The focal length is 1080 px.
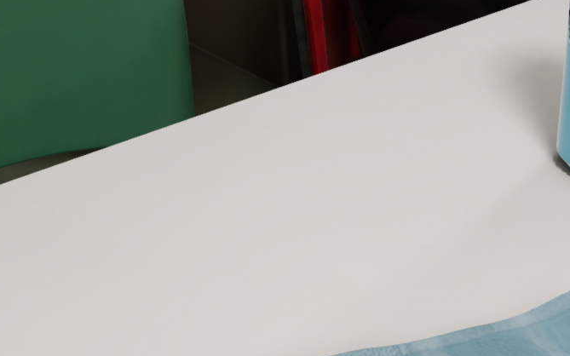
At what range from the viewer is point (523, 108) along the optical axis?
692mm

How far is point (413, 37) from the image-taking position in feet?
3.659

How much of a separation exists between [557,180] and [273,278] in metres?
0.183

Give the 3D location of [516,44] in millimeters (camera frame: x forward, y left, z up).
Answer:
(784, -170, 98)

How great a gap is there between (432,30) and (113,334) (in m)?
0.685

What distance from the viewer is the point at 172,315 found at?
51.6 centimetres

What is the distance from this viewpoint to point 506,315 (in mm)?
502

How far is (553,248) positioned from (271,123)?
0.215 metres

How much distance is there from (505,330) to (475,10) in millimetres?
674

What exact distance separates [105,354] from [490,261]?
0.195 m

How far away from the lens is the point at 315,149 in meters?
0.655

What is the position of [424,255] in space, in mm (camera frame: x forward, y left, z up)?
(550, -72, -40)

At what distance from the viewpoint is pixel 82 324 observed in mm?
514

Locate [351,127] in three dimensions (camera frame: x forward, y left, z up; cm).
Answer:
(67.9, -4.2, 3.2)

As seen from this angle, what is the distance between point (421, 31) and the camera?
111.0 cm

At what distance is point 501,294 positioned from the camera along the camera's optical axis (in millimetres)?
517

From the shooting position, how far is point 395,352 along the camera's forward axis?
1.567 feet

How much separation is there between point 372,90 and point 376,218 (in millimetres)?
163
